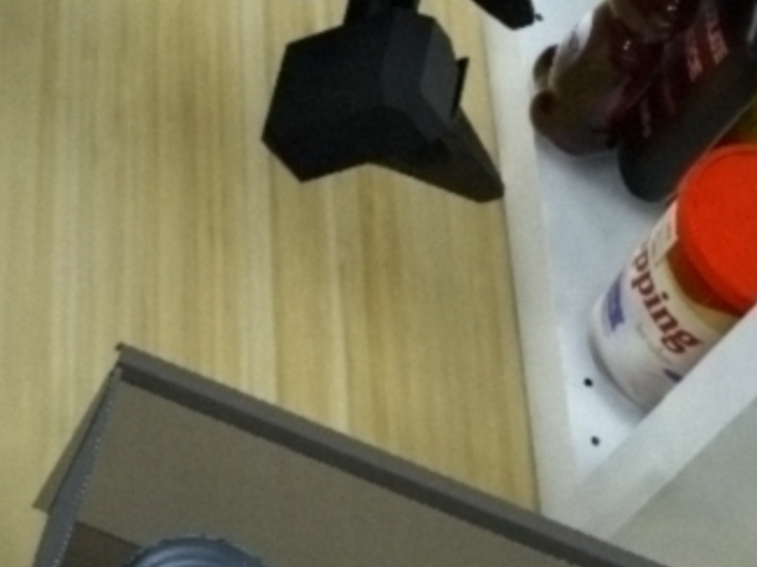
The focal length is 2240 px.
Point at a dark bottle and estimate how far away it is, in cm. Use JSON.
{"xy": [630, 22], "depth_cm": 105.6}
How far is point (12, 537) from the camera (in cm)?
93.3
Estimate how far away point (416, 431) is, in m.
1.051
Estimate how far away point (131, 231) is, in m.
1.040
